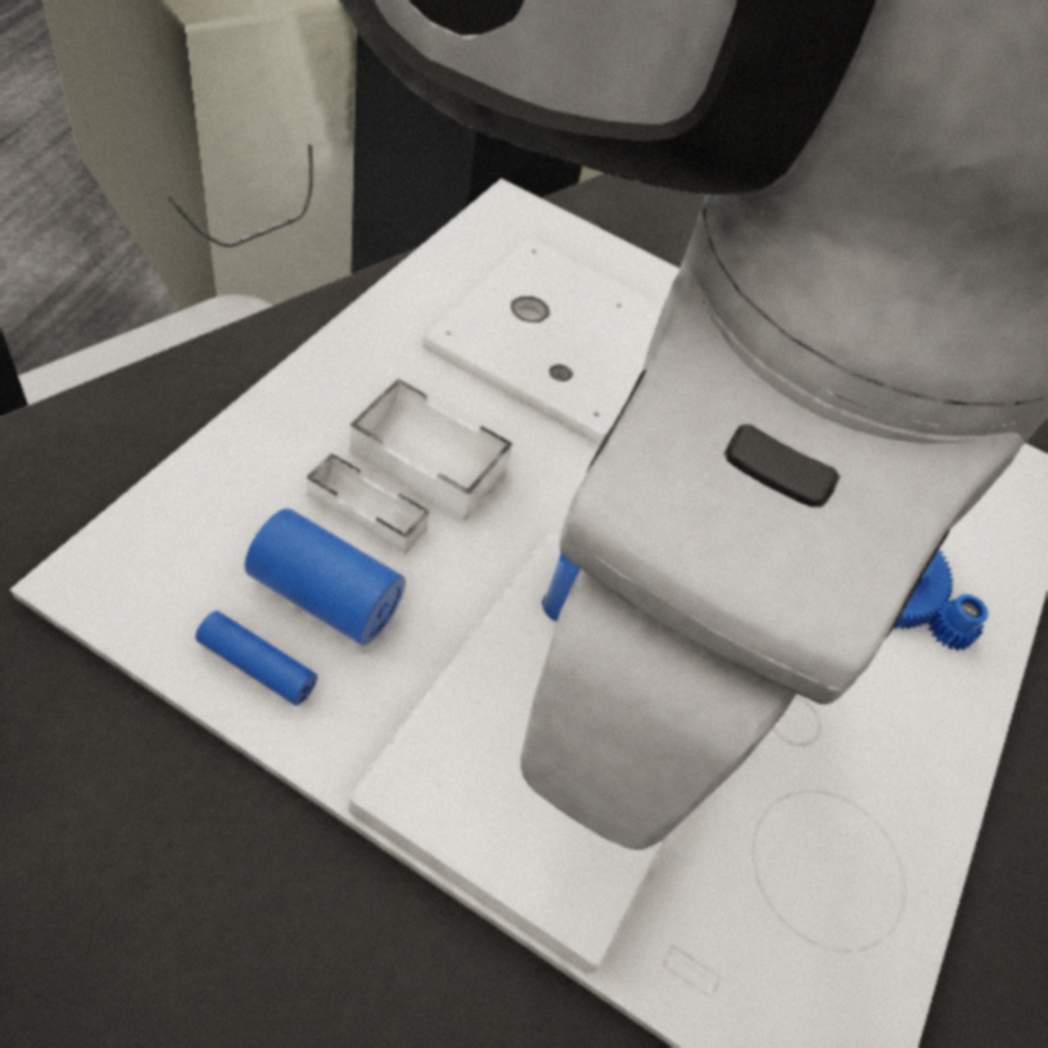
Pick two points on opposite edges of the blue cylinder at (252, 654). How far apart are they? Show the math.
Real span ≈ 5.2 cm
Edge pixels: (201, 622), (310, 692)
Span in pixels = sqrt((310 - 201)^2 + (692 - 622)^2) = 130 px
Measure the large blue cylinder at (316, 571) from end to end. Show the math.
Real span ≈ 6.6 cm
Edge pixels: (255, 534), (392, 617)
Span in pixels = sqrt((392 - 255)^2 + (617 - 534)^2) = 160 px
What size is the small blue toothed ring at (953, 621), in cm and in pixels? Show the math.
Real span ≈ 2.7 cm
Edge pixels: (939, 641), (980, 600)
Span in pixels = sqrt((980 - 939)^2 + (641 - 600)^2) = 58 px
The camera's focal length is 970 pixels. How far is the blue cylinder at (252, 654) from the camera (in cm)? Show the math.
Depth = focal length * real span / span in pixels = 970 * 5.2 / 130 = 38.8 cm
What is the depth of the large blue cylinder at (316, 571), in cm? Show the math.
Depth = focal length * real span / span in pixels = 970 * 6.6 / 160 = 40.0 cm
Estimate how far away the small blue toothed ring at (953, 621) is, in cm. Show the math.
Depth = focal length * real span / span in pixels = 970 * 2.7 / 58 = 45.2 cm
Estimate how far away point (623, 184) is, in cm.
64.2
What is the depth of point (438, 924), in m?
0.35
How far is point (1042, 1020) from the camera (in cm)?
36.3
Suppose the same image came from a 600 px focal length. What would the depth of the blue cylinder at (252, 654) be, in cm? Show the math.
Depth = focal length * real span / span in pixels = 600 * 5.2 / 130 = 24.0 cm
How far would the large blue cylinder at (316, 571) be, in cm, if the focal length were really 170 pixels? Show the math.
Depth = focal length * real span / span in pixels = 170 * 6.6 / 160 = 7.0 cm
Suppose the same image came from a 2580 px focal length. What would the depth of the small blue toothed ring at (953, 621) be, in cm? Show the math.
Depth = focal length * real span / span in pixels = 2580 * 2.7 / 58 = 120.1 cm
